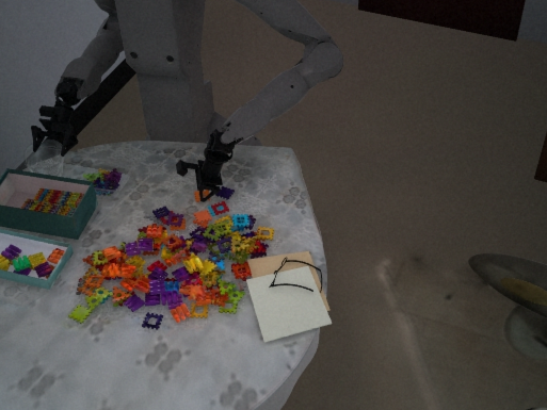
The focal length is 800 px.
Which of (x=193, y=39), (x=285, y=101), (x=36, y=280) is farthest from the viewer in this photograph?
(x=193, y=39)

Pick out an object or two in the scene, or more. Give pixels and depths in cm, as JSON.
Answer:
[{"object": "teal box", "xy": [4, 201], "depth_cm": 249.9}, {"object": "white sheet", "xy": [298, 313], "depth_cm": 216.1}]

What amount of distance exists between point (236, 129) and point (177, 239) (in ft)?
1.19

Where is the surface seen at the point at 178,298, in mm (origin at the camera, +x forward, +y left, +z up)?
(2205, 261, -258)

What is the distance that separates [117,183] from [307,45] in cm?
74.0

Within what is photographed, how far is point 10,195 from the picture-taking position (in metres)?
2.52

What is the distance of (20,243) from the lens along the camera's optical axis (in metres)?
2.38

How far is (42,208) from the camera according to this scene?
2420 millimetres

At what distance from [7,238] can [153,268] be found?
47.2cm

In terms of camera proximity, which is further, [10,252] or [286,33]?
[286,33]

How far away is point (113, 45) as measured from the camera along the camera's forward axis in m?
2.73

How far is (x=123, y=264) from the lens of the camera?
7.419 ft

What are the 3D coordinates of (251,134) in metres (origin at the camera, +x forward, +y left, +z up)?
(2.358, 0.066, 0.206)

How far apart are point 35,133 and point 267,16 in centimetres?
79.8

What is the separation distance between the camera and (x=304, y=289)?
2.22 m

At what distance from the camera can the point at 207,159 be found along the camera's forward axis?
238.3 cm

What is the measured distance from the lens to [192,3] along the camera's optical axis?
258.1 cm

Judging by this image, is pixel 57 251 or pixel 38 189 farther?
pixel 38 189
